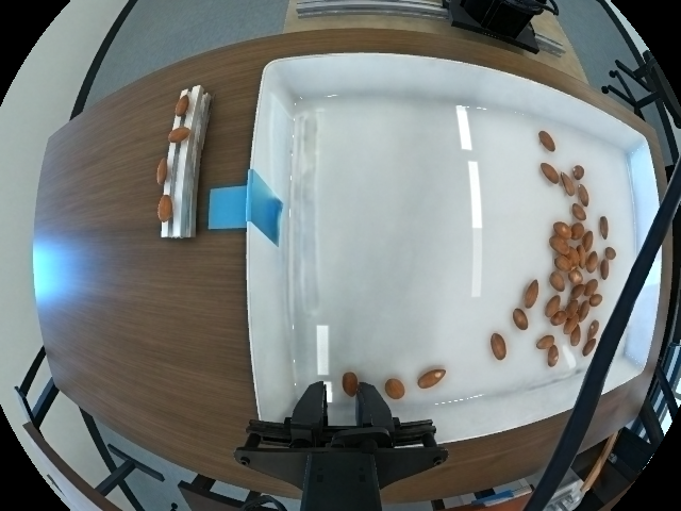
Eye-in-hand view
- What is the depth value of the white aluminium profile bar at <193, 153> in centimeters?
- 16.3cm
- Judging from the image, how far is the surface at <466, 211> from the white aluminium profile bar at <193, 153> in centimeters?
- 20.4cm
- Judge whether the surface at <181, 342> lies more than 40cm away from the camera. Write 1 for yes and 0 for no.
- 0
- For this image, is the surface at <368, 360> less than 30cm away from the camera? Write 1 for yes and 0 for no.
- 1
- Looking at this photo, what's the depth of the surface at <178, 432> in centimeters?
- 17.9cm
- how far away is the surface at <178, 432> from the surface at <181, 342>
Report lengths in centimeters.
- 11.4cm
